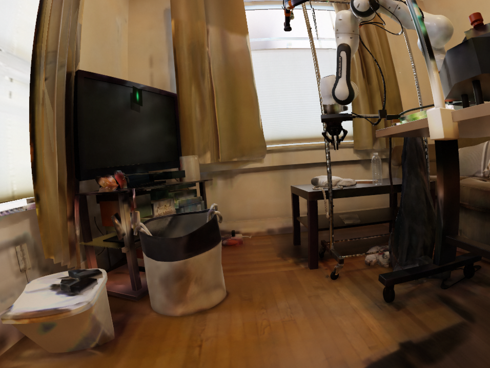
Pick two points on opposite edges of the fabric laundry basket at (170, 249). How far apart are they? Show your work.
Real size ~ 34.7 cm
Edge pixels: (145, 272), (221, 254)
Size in pixels = sqrt((221 - 145)**2 + (272 - 254)**2) = 78 px
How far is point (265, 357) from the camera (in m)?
0.752
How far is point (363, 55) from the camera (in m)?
1.992
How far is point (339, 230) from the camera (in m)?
2.205
